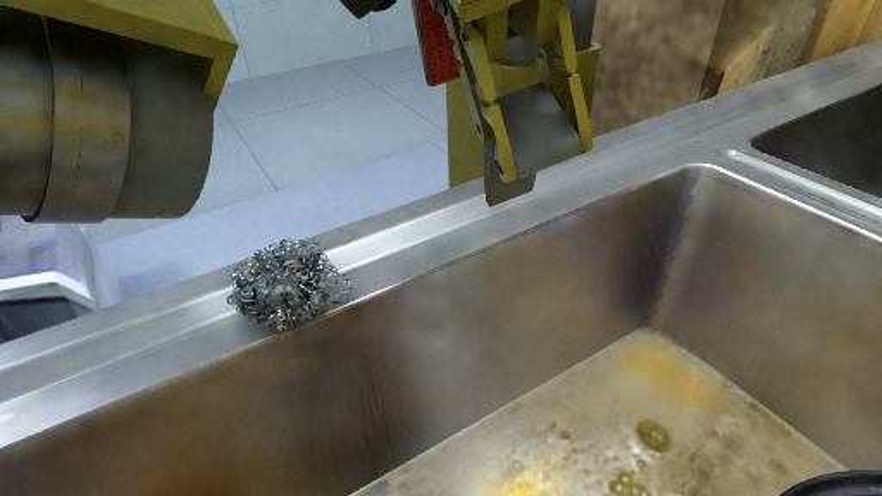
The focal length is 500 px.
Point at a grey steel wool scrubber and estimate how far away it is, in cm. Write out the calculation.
Position in the image: (283, 288)
Edges: (265, 248), (303, 318)
Size in pixels = √((303 - 265)² + (318 - 248)²) = 80 px
Physical size ≈ 4.3 cm
Distance from the camera = focal length × physical size / size in pixels = 500 × 4.3 / 80 = 26.9 cm
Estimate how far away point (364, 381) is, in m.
0.324
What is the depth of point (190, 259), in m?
1.611
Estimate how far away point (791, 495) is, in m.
0.308
